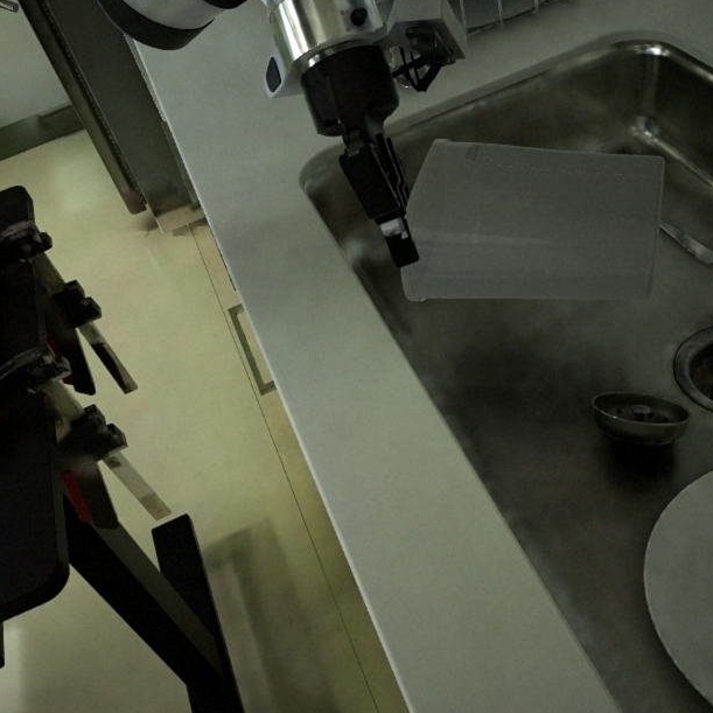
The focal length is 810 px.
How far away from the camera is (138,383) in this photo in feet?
6.383

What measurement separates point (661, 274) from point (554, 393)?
18.5cm

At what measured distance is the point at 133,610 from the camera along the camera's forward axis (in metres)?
1.064

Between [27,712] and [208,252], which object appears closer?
[27,712]

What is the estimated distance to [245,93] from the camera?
3.221 ft

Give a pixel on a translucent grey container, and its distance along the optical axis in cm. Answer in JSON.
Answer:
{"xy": [592, 211], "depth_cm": 64.7}

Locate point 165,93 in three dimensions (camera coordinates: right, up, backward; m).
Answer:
(-0.245, 0.337, -1.034)

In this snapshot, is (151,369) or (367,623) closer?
(367,623)

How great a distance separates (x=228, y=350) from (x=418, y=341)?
1.193 metres

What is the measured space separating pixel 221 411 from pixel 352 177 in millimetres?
1253

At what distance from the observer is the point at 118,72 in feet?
6.544

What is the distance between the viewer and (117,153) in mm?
2122

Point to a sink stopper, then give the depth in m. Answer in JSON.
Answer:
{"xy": [621, 430], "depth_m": 0.643}

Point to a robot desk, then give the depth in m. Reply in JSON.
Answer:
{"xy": [26, 540], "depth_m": 0.599}

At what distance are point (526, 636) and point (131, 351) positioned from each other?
5.658ft

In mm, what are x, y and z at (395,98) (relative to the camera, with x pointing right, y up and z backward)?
(32, 211, -661)

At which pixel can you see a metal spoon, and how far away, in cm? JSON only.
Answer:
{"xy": [686, 239], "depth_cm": 82.8}

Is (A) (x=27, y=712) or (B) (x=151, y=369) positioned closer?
(A) (x=27, y=712)

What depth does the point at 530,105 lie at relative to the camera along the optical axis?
35.34 inches

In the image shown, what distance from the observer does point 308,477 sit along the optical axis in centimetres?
163.3

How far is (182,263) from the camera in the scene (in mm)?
2244
